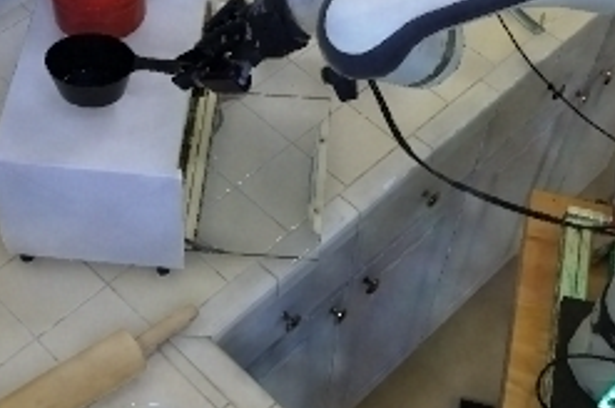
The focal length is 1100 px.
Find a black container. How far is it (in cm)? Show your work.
Position in the image: (73, 65)
Edges: (47, 69), (181, 69)
Size in the image = 181 - 47 = 134 px
True size ≈ 15.4 cm
Depth = focal length * true size / size in the image = 1100 * 15.4 / 134 = 126.4 cm
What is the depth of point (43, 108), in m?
1.299
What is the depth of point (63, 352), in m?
1.332
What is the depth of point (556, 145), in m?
2.115
